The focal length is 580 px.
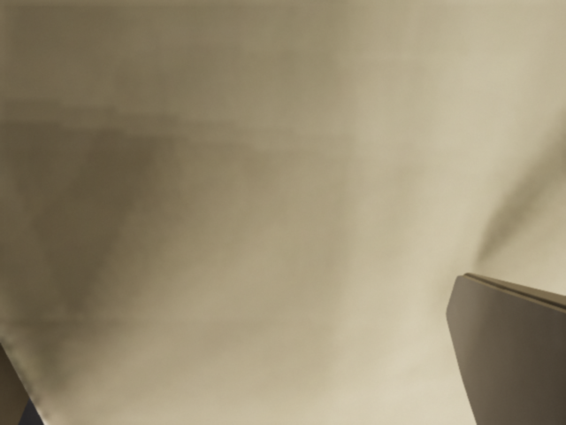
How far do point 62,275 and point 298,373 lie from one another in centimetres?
5.2

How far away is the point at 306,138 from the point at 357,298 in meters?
0.038

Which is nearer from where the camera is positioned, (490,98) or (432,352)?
(490,98)

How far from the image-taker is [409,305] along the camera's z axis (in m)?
0.111

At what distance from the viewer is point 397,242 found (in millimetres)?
98

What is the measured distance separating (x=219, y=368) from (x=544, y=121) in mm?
68

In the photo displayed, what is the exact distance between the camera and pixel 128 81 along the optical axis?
2.39 inches

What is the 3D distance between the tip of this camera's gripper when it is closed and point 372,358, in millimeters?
30

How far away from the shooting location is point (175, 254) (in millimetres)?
78

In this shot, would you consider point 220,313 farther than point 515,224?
No

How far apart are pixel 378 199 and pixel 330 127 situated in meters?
0.018

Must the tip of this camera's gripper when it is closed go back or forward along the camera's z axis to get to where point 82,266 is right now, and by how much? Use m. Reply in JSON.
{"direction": "back", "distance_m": 0.035}

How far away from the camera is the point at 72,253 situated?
2.77 inches

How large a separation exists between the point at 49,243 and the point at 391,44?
0.048m

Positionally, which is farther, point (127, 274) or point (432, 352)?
point (432, 352)

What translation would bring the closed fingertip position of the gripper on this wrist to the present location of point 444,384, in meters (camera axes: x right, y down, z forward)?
(0.045, 0.026, 0.032)

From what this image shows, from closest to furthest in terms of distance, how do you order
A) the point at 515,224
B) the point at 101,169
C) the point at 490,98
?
the point at 101,169
the point at 490,98
the point at 515,224

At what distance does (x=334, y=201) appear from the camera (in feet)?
0.279

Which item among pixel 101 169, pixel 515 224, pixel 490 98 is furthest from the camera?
pixel 515 224

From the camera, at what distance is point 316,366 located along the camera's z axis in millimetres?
109

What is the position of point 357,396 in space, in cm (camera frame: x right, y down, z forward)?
(1.6, 3.9, 12.3)

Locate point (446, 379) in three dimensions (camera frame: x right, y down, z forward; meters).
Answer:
(0.039, 0.040, 0.138)

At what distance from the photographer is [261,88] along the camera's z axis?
0.068m

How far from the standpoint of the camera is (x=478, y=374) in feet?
0.304

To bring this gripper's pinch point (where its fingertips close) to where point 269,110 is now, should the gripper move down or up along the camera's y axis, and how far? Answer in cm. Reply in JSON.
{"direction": "up", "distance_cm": 2.7}

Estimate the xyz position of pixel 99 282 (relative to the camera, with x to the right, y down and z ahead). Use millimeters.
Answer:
(-24, 9, 75)

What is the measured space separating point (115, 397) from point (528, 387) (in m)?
0.060
